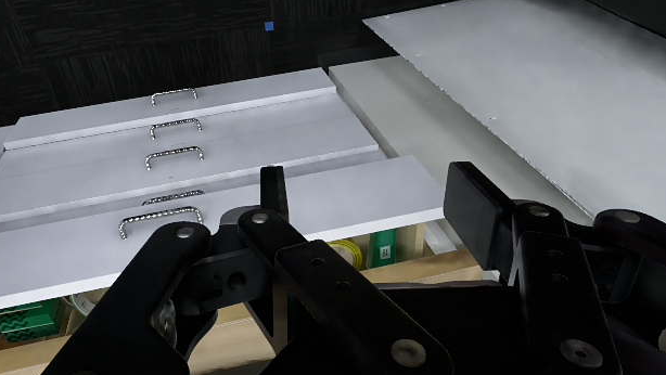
Verify: the spot at pixel 88,31 has smaller depth from the camera than the green carton seen at 14,334.
Options: Yes | No
No
Is the spot at pixel 90,77 further back in the scene than the spot at pixel 285,268?
Options: Yes | No
Yes
nearer the camera? the spot at pixel 363,300 or the spot at pixel 55,323
Options: the spot at pixel 55,323 | the spot at pixel 363,300
the spot at pixel 363,300
